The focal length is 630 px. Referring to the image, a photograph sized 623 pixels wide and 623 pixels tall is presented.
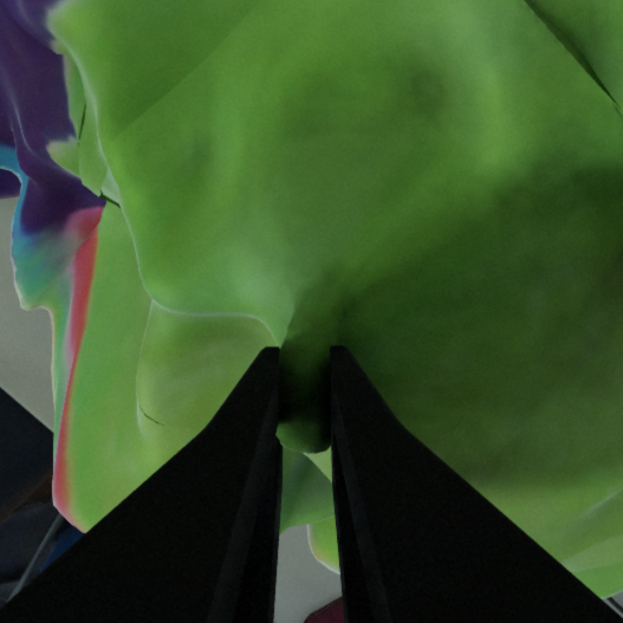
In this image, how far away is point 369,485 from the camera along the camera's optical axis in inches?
2.70

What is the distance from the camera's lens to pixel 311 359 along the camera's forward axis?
0.11m

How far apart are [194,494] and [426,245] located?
8.7 cm

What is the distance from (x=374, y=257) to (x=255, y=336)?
0.05 metres

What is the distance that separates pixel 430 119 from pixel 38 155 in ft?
0.49

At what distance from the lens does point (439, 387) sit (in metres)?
0.14

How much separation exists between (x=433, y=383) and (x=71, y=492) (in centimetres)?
11.5

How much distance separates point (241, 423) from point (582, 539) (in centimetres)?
15.2

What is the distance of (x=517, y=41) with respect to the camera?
136 mm

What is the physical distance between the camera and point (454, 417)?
0.15 metres

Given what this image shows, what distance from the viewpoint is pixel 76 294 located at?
0.788ft

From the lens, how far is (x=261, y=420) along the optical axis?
0.09 meters

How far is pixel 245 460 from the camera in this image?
0.07 meters

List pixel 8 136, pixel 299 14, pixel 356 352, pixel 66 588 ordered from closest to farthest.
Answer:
pixel 66 588
pixel 356 352
pixel 299 14
pixel 8 136

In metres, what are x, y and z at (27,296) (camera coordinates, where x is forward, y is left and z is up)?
(0.255, 0.114, 0.006)

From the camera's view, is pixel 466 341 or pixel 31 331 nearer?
pixel 466 341

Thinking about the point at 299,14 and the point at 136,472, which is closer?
the point at 299,14

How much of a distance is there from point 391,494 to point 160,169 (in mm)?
105

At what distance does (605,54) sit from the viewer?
0.507ft

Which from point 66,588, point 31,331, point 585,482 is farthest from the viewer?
point 31,331

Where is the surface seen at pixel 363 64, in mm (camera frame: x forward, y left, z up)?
(152, -13, 59)

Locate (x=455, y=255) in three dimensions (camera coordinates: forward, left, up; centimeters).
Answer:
(14.1, -3.2, 1.2)

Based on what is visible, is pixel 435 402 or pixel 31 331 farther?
pixel 31 331
